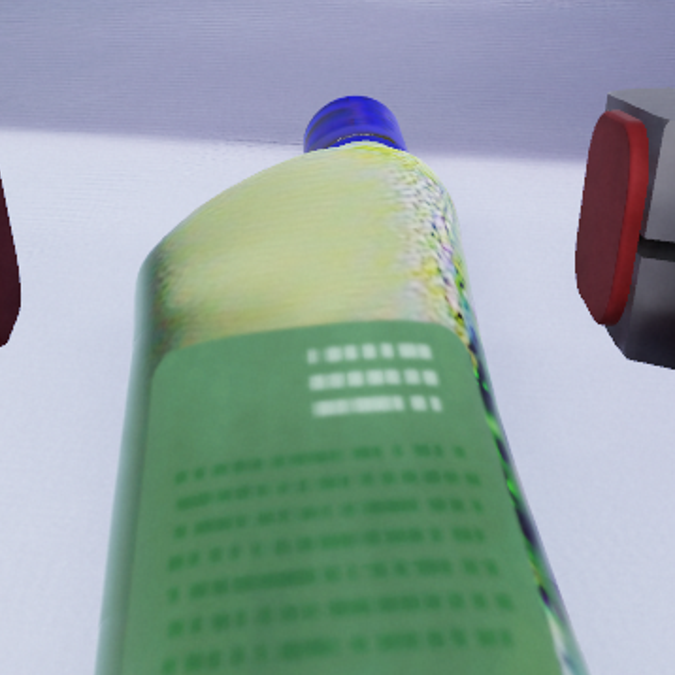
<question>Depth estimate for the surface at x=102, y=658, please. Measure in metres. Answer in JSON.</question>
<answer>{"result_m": 0.114}</answer>
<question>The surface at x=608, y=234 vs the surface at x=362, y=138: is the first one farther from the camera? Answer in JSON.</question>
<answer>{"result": false}</answer>
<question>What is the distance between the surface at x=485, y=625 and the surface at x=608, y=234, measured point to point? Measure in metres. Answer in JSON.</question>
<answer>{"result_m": 0.062}</answer>
